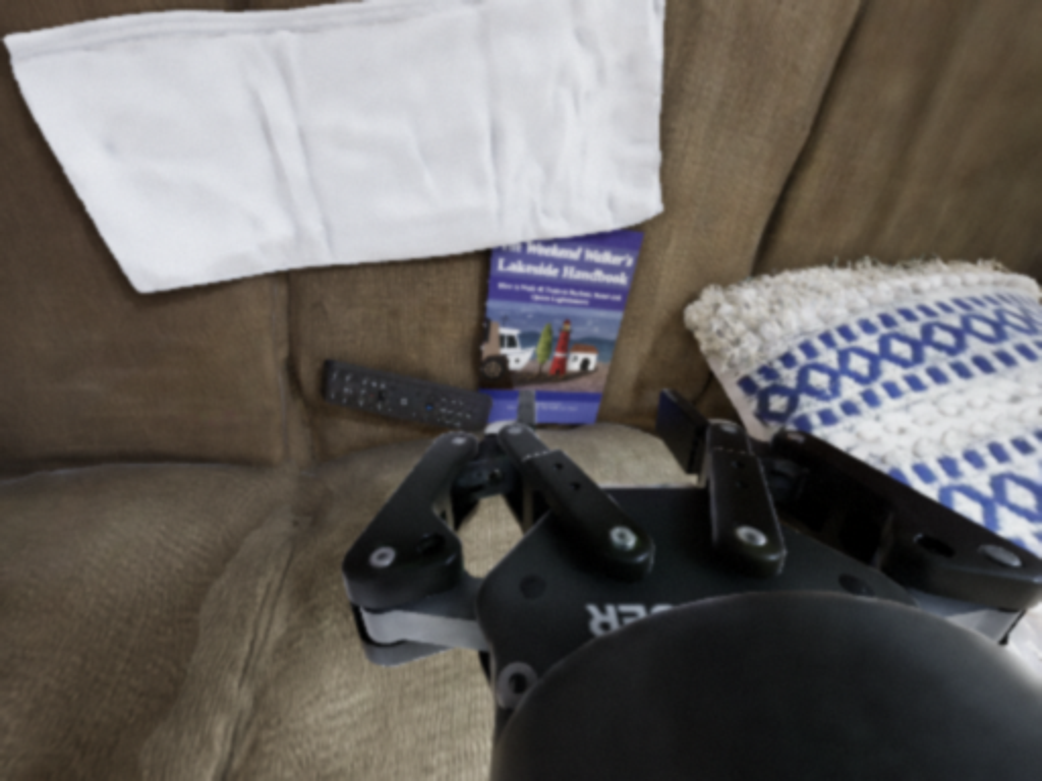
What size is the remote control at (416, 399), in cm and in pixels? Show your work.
Real size: about 17.6 cm
Edge pixels: (321, 379), (488, 414)
Size in pixels = sqrt((488 - 321)^2 + (414 - 379)^2) = 171 px
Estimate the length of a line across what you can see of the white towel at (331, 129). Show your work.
Real size: about 46.6 cm
Edge pixels: (61, 163), (661, 88)
Size in pixels = sqrt((661 - 61)^2 + (163 - 88)^2) = 605 px
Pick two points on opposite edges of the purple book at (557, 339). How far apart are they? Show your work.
Real size: about 21.5 cm
Edge pixels: (550, 422), (567, 236)
Size in pixels = sqrt((567 - 550)^2 + (422 - 236)^2) = 187 px
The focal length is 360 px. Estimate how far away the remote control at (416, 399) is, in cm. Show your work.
Distance = focal length * real size / size in pixels = 360 * 17.6 / 171 = 37.1 cm
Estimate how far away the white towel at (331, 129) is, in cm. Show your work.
Distance = focal length * real size / size in pixels = 360 * 46.6 / 605 = 27.7 cm
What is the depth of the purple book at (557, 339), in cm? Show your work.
Distance = focal length * real size / size in pixels = 360 * 21.5 / 187 = 41.4 cm
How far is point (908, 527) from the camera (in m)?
0.08
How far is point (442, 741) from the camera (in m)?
0.21
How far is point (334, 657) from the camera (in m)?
0.26
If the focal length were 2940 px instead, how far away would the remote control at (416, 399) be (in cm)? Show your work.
Distance = focal length * real size / size in pixels = 2940 * 17.6 / 171 = 302.6 cm
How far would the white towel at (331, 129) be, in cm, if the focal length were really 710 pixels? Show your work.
Distance = focal length * real size / size in pixels = 710 * 46.6 / 605 = 54.7 cm
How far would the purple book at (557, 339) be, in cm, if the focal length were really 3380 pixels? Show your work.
Distance = focal length * real size / size in pixels = 3380 * 21.5 / 187 = 388.6 cm
